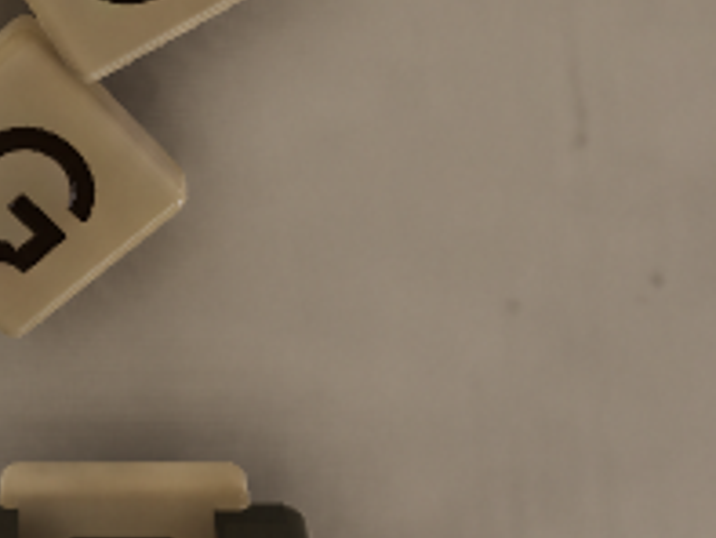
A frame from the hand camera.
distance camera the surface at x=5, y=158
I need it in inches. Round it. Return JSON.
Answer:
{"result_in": 6}
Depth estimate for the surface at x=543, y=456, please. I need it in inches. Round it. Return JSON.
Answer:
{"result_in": 7}
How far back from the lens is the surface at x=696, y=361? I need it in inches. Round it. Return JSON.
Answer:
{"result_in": 7}
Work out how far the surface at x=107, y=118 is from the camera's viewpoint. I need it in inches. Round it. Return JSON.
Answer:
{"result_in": 6}
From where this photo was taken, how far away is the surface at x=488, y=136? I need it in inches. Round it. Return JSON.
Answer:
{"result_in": 6}
